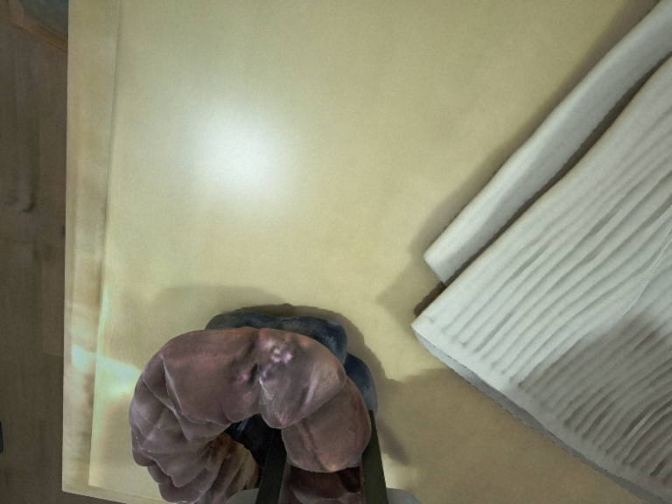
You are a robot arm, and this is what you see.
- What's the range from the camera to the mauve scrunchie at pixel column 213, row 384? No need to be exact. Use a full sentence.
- In this image, the depth of the mauve scrunchie at pixel column 213, row 384 is roughly 0.07 m.
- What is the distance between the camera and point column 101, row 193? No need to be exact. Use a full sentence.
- In this image, the depth of point column 101, row 193 is roughly 0.09 m.
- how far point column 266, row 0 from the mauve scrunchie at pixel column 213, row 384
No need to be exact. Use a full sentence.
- The actual distance between point column 266, row 0 and the mauve scrunchie at pixel column 213, row 384 is close to 0.13 m.
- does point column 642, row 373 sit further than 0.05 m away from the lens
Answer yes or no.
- Yes
